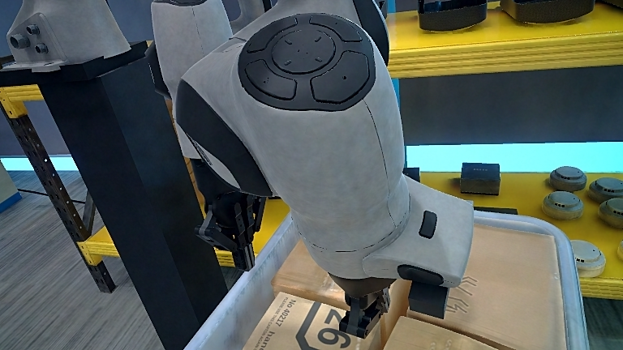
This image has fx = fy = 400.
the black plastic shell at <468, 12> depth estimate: 31 in
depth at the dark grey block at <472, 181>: 48 in
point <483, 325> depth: 18 in
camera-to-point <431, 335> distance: 18 in
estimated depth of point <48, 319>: 53 in
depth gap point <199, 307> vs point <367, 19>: 26 in
